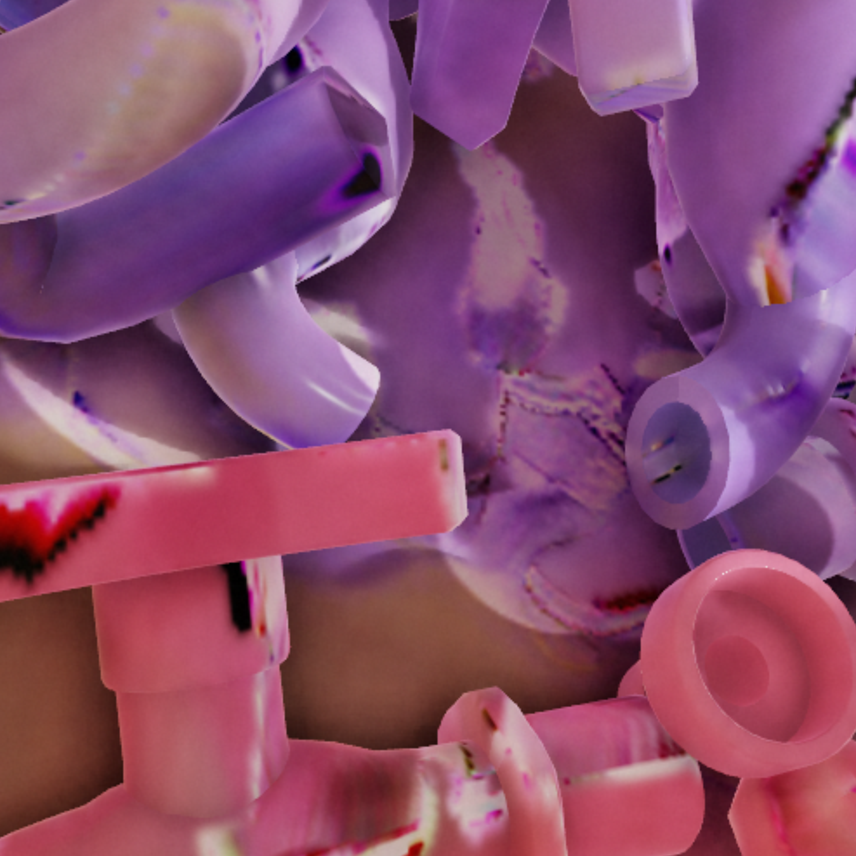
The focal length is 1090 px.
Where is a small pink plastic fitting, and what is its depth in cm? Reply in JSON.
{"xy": [790, 695], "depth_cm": 12.7}
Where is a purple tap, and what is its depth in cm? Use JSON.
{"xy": [775, 139], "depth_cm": 11.5}
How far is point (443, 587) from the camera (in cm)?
14.2
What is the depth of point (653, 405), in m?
0.13
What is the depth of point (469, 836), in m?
0.11
